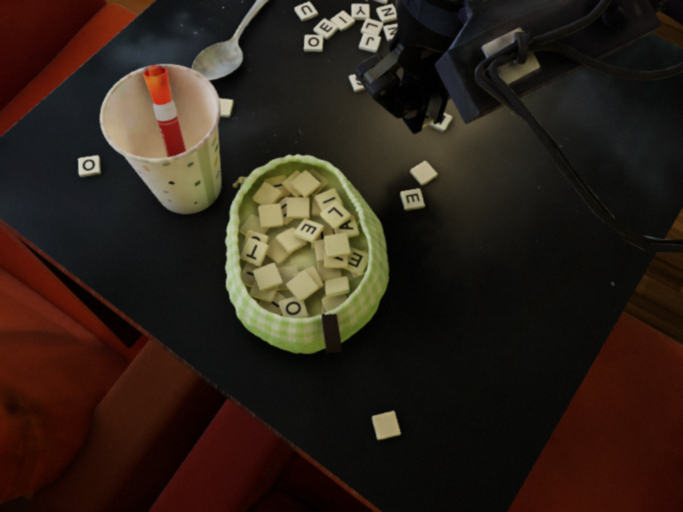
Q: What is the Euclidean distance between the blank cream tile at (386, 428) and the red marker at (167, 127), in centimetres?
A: Around 29.3 cm.
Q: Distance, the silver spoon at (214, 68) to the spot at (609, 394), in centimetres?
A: Around 74.0 cm.
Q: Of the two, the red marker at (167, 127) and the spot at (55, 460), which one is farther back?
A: The spot at (55, 460).
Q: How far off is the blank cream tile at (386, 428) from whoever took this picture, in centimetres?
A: Around 50.3 cm.
